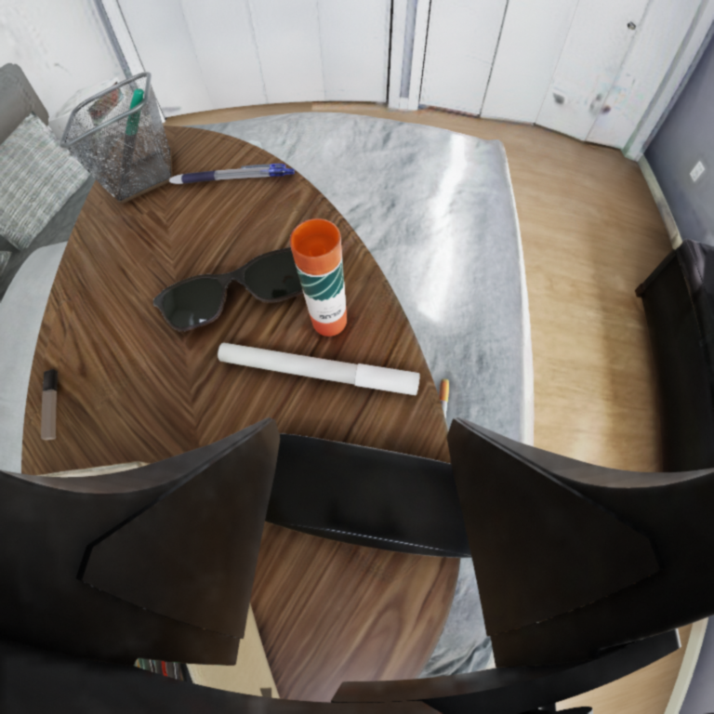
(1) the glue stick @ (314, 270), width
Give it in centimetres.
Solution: 2.5 centimeters
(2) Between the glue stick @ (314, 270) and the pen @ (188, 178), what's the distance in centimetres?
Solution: 25.2 centimeters
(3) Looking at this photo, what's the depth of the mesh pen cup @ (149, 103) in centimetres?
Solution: 24.9 centimeters
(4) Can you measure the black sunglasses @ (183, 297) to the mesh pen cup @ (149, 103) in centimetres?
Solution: 20.3 centimeters
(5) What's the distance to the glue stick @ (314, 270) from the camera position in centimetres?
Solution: 18.6 centimeters
